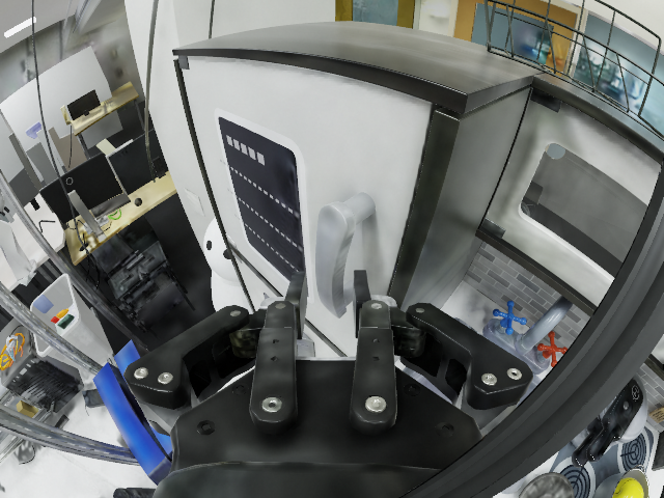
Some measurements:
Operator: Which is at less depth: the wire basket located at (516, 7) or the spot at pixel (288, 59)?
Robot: spot at pixel (288, 59)
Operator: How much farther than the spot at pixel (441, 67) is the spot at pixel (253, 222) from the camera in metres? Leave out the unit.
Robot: 0.190
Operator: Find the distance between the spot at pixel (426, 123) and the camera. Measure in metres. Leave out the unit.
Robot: 0.098
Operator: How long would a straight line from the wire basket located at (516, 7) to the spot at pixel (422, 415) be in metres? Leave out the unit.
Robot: 0.307
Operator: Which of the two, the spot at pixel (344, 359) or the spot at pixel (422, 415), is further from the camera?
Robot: spot at pixel (344, 359)
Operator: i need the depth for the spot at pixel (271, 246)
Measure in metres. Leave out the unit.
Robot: 0.292
